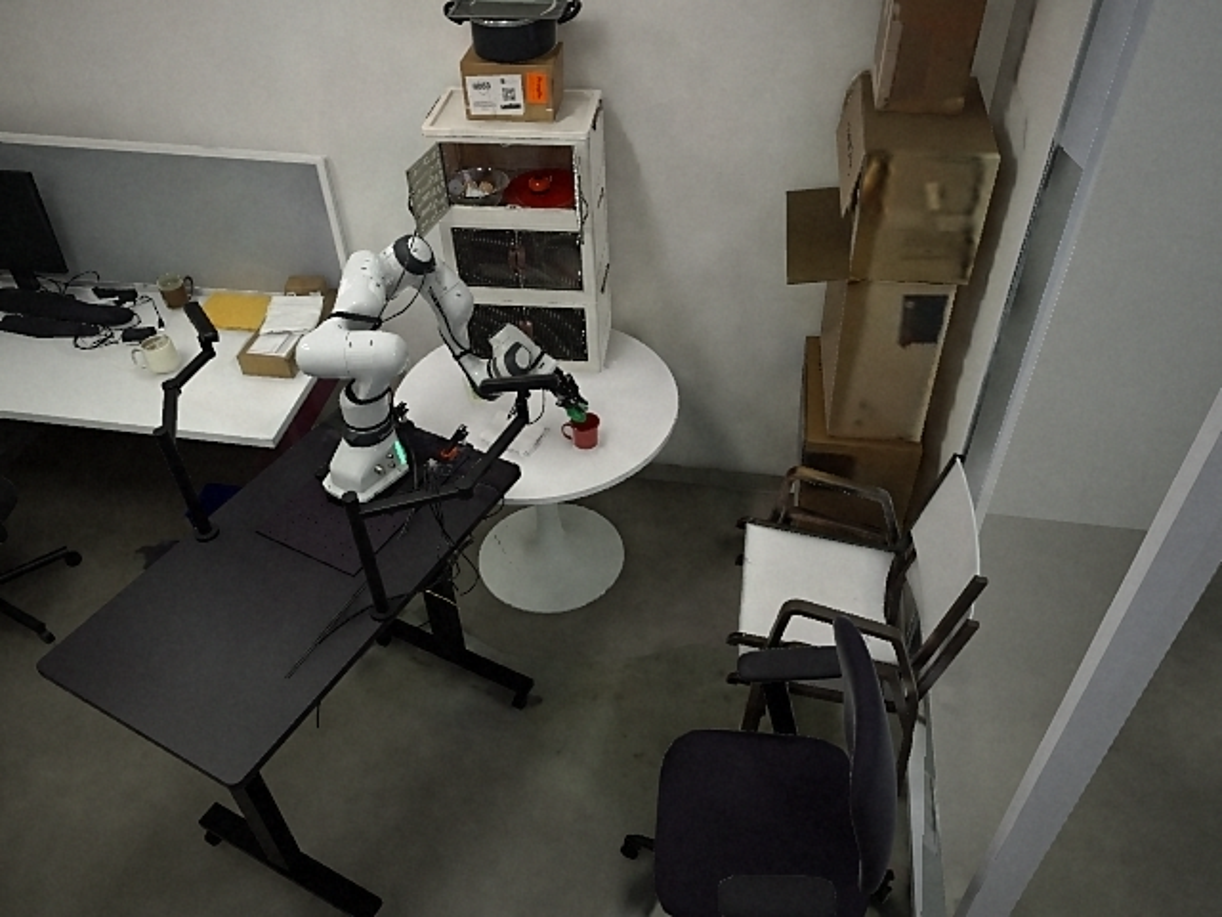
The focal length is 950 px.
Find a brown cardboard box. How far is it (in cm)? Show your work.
Location: (484, 81)
Edges: (462, 82), (563, 82)
Size in pixels = 563 - 462 = 101 px
Real size: about 28.0 cm
Distance = focal length * real size / size in pixels = 950 * 28.0 / 101 = 263.4 cm
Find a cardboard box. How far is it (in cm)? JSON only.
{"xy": [923, 234], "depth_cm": 235.4}
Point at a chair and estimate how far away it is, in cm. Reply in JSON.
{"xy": [810, 587], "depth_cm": 267.8}
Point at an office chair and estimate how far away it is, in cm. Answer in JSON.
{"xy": [713, 851], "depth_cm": 215.4}
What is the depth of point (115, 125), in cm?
317.8
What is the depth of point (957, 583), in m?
2.315
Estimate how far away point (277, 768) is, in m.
2.908
